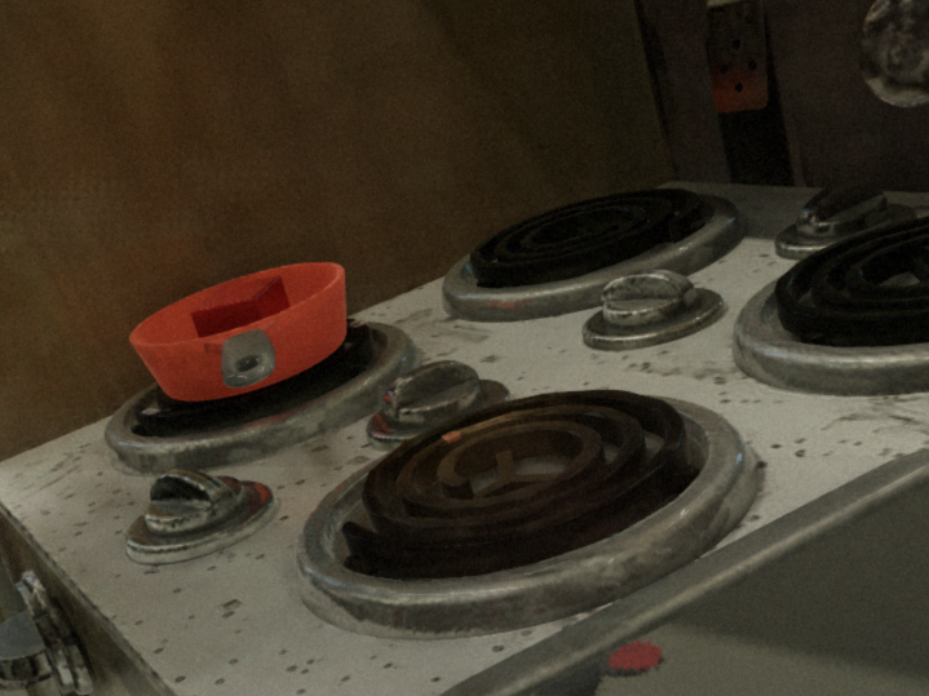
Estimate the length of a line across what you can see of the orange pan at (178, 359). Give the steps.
Real size ≈ 8.2 cm
Edge pixels: (147, 366), (346, 300)
Size in the image = sqrt((346 - 147)^2 + (366 - 300)^2) = 210 px
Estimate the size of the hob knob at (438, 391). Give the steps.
Real size ≈ 3.6 cm
Edge pixels: (383, 409), (479, 378)
Size in the image = sqrt((479 - 383)^2 + (409 - 378)^2) = 101 px
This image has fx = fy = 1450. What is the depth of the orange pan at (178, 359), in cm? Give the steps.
Depth = focal length * real size / size in the image = 1450 * 8.2 / 210 = 56.6 cm
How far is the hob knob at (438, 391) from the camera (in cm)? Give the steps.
Depth = focal length * real size / size in the image = 1450 * 3.6 / 101 = 51.7 cm
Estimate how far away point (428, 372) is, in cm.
51.3
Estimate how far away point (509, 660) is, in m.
0.35
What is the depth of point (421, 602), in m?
0.37
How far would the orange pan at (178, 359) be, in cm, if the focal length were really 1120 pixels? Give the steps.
Depth = focal length * real size / size in the image = 1120 * 8.2 / 210 = 43.7 cm
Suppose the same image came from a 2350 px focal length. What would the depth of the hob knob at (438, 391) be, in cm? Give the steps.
Depth = focal length * real size / size in the image = 2350 * 3.6 / 101 = 83.8 cm
